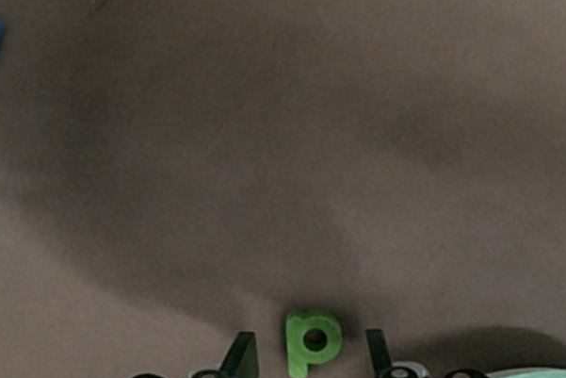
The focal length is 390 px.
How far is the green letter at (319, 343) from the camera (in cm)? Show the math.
Actual size ≈ 2.4 cm
Edges: (287, 345), (341, 342)
Size in pixels = √((341 - 287)² + (345 - 342)²) = 54 px
Distance = focal length × actual size / size in pixels = 390 × 2.4 / 54 = 17.3 cm
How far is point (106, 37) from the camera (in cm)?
15.4
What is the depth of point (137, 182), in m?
0.164
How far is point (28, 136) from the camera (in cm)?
16.1
